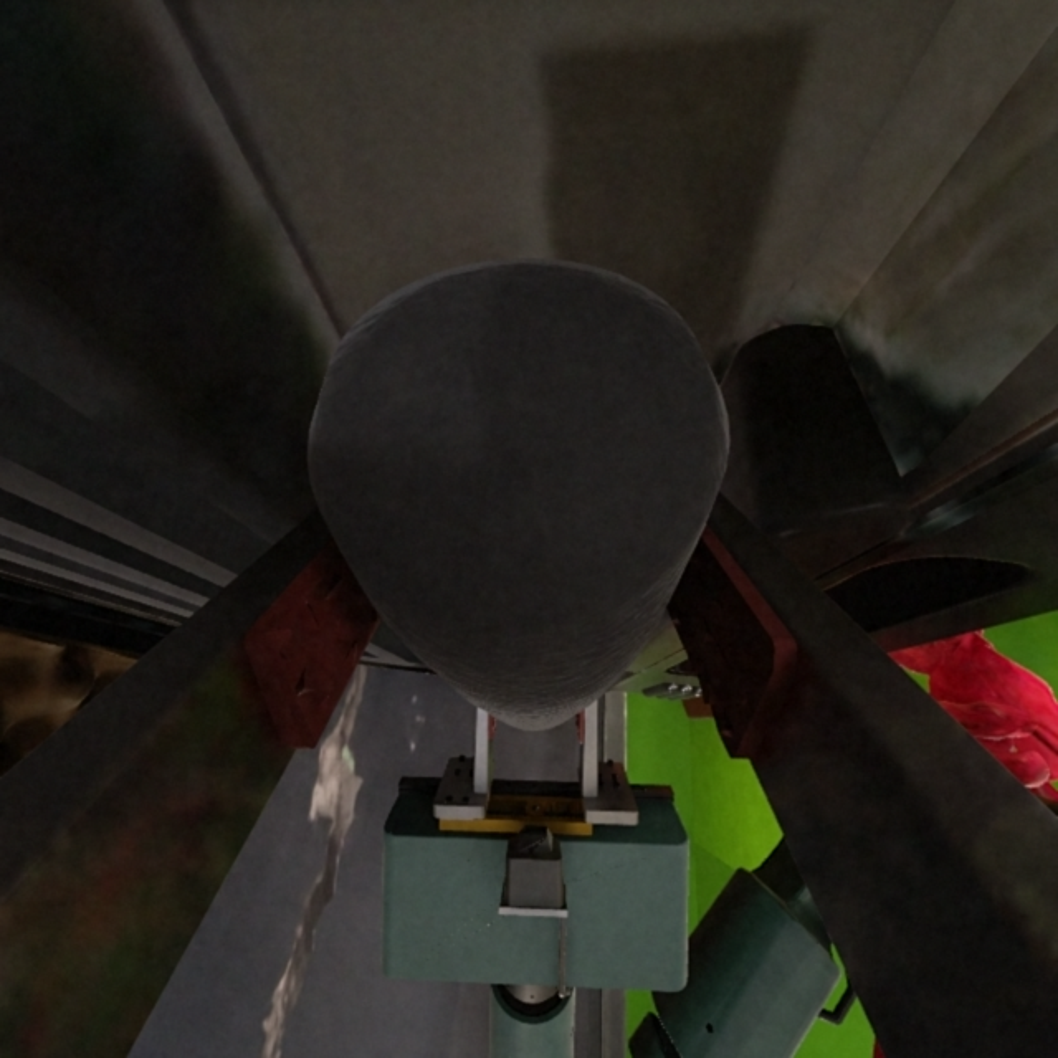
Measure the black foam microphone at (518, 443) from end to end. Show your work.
Real size ≈ 4.6 cm
Endpoints: (413, 654), (605, 269)
Apparent size = √((605 - 413)² + (654 - 269)²) = 430 px
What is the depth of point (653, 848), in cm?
19.2
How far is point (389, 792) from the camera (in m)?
0.38
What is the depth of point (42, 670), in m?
0.19
